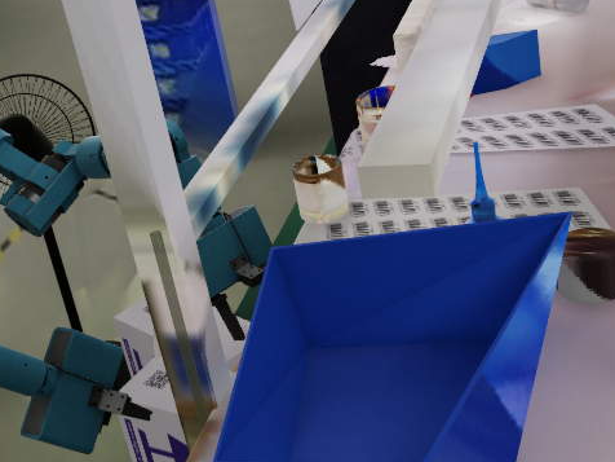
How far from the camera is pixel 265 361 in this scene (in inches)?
40.34

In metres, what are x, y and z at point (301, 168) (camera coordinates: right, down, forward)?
(-0.007, -0.072, 1.359)

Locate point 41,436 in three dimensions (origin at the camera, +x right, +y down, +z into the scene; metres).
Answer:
(-0.326, 0.252, 1.437)

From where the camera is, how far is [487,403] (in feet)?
3.00

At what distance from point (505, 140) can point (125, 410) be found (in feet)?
1.94

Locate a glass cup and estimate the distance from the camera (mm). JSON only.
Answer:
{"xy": [318, 181], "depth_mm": 1318}

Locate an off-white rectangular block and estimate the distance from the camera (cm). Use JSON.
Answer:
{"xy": [420, 16], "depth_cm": 119.5}

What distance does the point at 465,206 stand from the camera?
132.1 cm

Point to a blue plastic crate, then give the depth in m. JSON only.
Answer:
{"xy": [433, 399], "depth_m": 1.025}

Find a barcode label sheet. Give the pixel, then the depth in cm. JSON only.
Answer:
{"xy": [554, 133], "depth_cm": 144.3}

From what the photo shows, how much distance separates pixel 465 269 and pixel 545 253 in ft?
0.30

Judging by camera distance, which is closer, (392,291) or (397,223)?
(392,291)

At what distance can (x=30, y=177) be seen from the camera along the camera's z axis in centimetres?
186.2

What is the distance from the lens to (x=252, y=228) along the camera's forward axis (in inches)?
68.07

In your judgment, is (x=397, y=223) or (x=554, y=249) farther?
(x=397, y=223)

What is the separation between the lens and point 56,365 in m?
1.46

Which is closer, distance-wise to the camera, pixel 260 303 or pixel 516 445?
pixel 516 445

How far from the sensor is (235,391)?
96.3cm

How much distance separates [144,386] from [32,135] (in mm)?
1373

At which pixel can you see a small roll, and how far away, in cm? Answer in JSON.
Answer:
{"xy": [552, 0], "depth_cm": 181.0}

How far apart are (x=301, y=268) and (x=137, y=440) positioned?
0.79m

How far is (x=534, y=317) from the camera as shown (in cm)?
96.4
